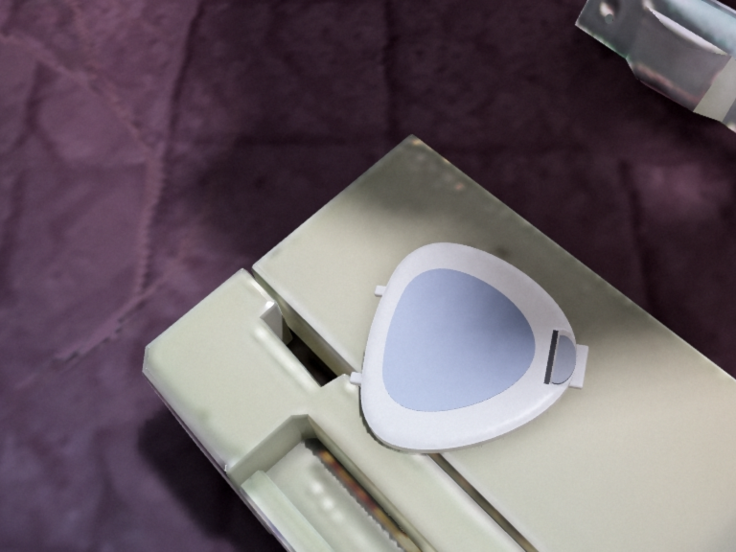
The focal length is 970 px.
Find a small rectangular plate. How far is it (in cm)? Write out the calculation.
Location: (714, 71)
Edges: (669, 97), (720, 3)
Span in pixels = sqrt((720 - 669)**2 + (97 - 3)**2) = 107 px
True span ~ 2.3 cm
Depth = focal length * true span / span in pixels = 970 * 2.3 / 107 = 20.9 cm
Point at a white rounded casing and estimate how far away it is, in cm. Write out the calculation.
Location: (439, 383)
Edges: (363, 411), (543, 289)
Span in pixels = sqrt((543 - 363)**2 + (411 - 289)**2) = 217 px
True span ~ 3.4 cm
Depth = focal length * true span / span in pixels = 970 * 3.4 / 217 = 15.2 cm
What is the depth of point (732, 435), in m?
0.14
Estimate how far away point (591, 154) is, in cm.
21.7
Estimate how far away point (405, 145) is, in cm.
17.6
